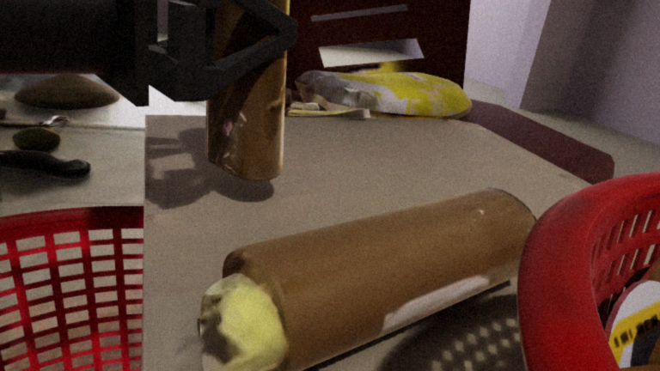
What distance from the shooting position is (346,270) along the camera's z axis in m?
0.183

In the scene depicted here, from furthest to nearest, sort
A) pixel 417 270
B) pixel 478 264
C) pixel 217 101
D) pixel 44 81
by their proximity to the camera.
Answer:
1. pixel 44 81
2. pixel 217 101
3. pixel 478 264
4. pixel 417 270

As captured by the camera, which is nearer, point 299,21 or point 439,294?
point 439,294

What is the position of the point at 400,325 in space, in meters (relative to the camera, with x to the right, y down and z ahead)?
(0.031, 0.062, 0.203)

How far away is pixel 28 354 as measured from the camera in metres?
0.482

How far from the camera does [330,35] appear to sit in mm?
709

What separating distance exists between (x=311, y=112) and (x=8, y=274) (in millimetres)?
354

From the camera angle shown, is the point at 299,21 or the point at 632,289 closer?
the point at 632,289

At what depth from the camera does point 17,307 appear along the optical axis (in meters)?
0.462

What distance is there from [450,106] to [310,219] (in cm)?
37.2

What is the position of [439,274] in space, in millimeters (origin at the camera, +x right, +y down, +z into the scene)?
(49, 40, 206)

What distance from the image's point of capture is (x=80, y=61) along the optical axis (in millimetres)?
217

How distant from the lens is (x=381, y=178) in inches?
15.53

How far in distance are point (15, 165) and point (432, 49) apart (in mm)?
1137

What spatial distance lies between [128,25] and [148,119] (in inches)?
10.66

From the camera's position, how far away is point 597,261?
13.9 cm

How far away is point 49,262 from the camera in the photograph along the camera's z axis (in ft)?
1.533

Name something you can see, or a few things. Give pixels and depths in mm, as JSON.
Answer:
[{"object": "large red basket", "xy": [70, 218], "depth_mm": 464}, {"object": "brown tube", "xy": [471, 249], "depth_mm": 219}]
